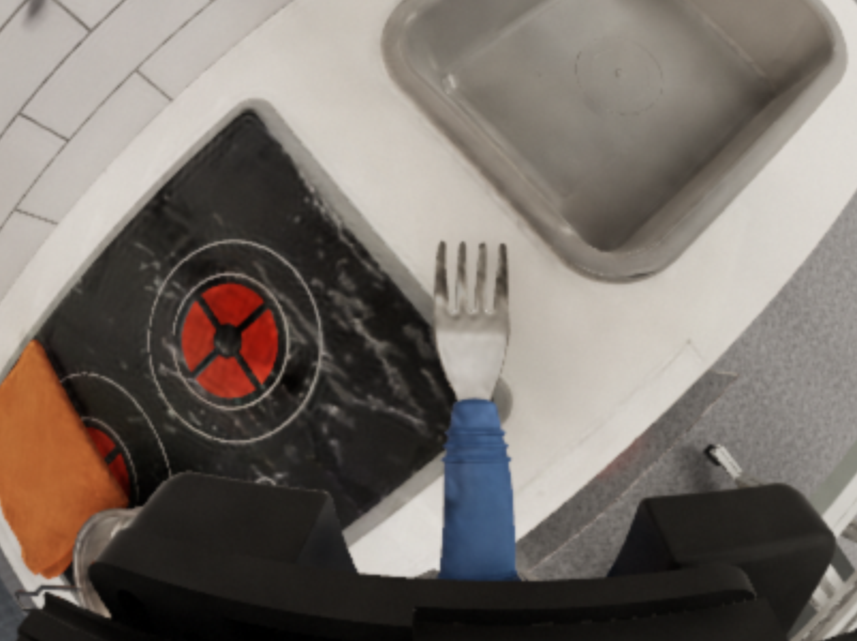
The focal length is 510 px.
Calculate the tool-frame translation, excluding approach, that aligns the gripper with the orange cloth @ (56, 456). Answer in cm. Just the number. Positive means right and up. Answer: (-22.0, -1.4)
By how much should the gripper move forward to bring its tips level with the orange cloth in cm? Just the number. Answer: 4.8
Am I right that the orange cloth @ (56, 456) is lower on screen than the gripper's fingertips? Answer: no
